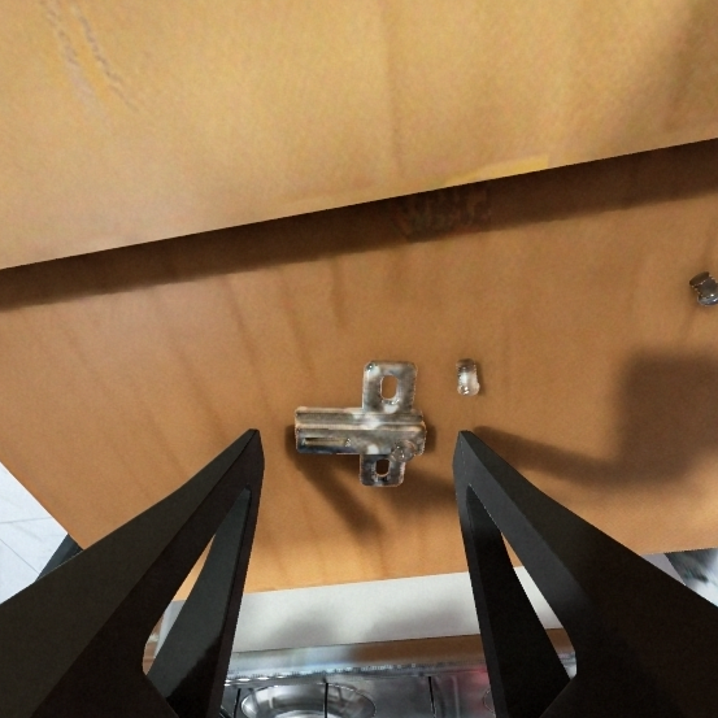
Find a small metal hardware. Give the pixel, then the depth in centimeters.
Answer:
[703, 284], 9.3 centimeters

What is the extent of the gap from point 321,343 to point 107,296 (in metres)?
0.05

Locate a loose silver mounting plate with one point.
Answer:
[327, 431]

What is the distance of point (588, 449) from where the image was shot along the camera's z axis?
0.412 ft

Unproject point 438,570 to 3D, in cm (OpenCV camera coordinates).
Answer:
(3.3, 8.9, 16.1)

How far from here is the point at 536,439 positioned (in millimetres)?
123

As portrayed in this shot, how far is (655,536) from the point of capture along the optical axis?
149 mm

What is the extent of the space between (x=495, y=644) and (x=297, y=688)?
15.43 inches

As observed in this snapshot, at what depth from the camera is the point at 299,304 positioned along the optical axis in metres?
0.10

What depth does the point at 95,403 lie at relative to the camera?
0.12 meters

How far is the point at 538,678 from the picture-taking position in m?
0.08

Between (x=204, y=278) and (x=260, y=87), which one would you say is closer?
(x=260, y=87)

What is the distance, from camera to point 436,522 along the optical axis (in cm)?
14.5

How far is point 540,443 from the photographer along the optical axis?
4.88 inches

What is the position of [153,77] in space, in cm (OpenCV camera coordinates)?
(-3.1, -4.3, 6.2)

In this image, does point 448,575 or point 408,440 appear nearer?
point 408,440

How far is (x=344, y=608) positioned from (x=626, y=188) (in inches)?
16.17

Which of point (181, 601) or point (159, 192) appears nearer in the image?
point (159, 192)

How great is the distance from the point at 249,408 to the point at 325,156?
7.4cm

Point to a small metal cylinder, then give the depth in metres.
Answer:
(465, 364), 0.104 metres
